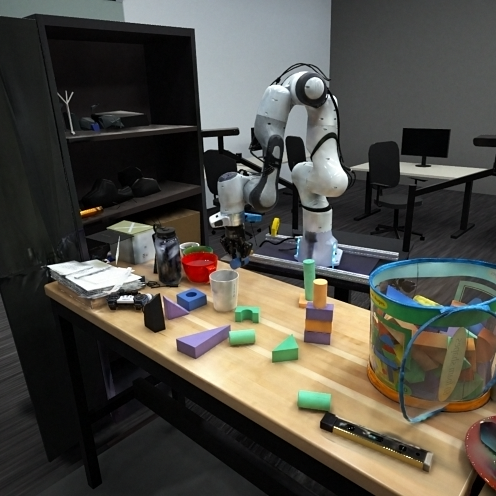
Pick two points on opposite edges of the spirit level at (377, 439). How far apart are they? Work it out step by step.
True size ≈ 4.0 cm
Edges: (373, 449), (380, 432)
Size in pixels = √((380 − 373)² + (449 − 432)²) = 18 px
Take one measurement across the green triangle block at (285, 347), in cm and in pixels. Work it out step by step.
True size ≈ 6.7 cm
Edges: (273, 349), (297, 346)
Size in pixels = √((297 − 273)² + (349 − 346)²) = 24 px
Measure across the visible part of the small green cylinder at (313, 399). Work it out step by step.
True size ≈ 7.4 cm
Edges: (297, 398), (330, 402)
Size in pixels = √((330 − 297)² + (402 − 398)²) = 33 px
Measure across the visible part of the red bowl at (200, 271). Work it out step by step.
True size ≈ 12.8 cm
Edges: (183, 267), (216, 267)
Size in pixels = 216 − 183 = 33 px
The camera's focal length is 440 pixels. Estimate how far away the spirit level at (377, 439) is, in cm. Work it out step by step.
Distance = focal length × true size / size in pixels = 440 × 4.0 / 18 = 97.8 cm
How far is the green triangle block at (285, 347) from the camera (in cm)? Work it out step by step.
Distance = focal length × true size / size in pixels = 440 × 6.7 / 24 = 122.8 cm
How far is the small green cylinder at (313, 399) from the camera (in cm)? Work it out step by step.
Distance = focal length × true size / size in pixels = 440 × 7.4 / 33 = 98.7 cm
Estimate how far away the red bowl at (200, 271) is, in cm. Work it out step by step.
Distance = focal length × true size / size in pixels = 440 × 12.8 / 33 = 170.7 cm
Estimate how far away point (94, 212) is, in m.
2.156
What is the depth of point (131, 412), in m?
2.534
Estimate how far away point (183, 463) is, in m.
2.144
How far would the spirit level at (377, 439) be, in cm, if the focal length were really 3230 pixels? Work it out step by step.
Distance = focal length × true size / size in pixels = 3230 × 4.0 / 18 = 717.8 cm
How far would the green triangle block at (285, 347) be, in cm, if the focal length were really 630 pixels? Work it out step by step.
Distance = focal length × true size / size in pixels = 630 × 6.7 / 24 = 175.9 cm
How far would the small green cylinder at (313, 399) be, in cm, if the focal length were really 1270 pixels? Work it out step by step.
Distance = focal length × true size / size in pixels = 1270 × 7.4 / 33 = 284.8 cm
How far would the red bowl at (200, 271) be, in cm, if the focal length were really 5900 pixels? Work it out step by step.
Distance = focal length × true size / size in pixels = 5900 × 12.8 / 33 = 2288.5 cm
